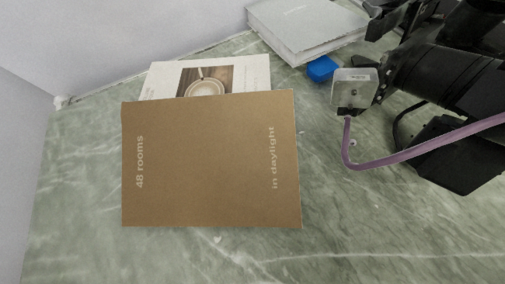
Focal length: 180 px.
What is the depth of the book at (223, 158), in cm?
21.6
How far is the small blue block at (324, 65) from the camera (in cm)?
31.8
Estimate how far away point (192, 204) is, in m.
0.204
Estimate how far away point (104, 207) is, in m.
0.259
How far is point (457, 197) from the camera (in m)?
0.216
